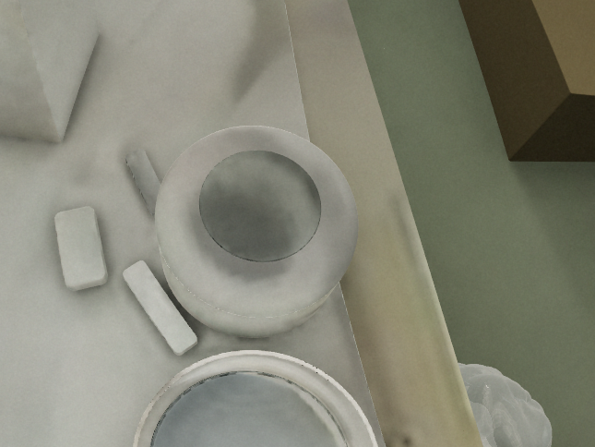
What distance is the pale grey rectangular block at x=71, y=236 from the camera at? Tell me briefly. About 40.9 cm.
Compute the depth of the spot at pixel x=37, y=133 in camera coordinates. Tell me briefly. Around 44.1 cm.
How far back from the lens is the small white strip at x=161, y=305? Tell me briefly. Estimated at 40.6 cm.
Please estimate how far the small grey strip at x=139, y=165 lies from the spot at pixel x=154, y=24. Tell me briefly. ~16.3 cm
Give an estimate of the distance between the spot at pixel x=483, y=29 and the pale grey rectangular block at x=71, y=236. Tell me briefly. It comes to 92.2 cm.
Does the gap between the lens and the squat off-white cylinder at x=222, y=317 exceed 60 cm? No.
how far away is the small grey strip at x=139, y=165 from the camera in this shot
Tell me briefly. The depth is 45.2 cm.
